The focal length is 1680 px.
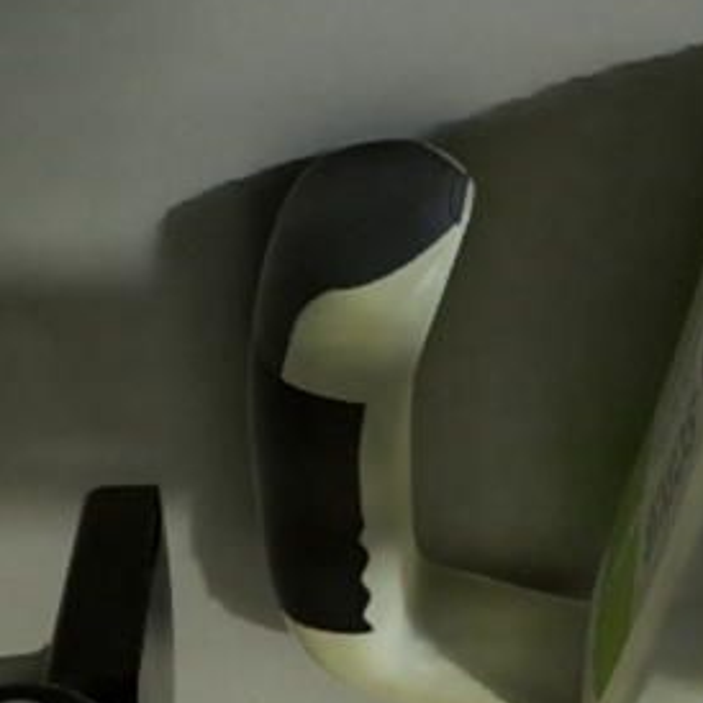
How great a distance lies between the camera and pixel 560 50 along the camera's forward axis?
128mm

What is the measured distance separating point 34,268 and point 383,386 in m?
0.032

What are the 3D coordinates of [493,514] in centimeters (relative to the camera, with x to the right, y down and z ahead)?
(1.6, 1.8, 18.8)

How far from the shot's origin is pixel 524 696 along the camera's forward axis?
0.634 ft

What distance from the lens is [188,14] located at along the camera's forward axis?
0.401ft

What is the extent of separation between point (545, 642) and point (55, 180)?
0.089m

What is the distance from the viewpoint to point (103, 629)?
0.407 feet

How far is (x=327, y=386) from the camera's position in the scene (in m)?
0.141

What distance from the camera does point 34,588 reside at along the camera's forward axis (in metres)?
0.196

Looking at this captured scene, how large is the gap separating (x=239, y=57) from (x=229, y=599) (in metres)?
0.092

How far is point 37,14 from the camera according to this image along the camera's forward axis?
12.1 cm

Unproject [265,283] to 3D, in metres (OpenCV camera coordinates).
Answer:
(-0.007, -0.006, 0.138)

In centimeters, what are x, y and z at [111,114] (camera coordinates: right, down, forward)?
(-1.9, -1.9, 13.0)

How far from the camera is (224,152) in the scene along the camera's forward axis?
135 millimetres

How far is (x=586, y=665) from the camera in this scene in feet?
0.634

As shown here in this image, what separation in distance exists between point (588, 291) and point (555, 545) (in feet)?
0.163
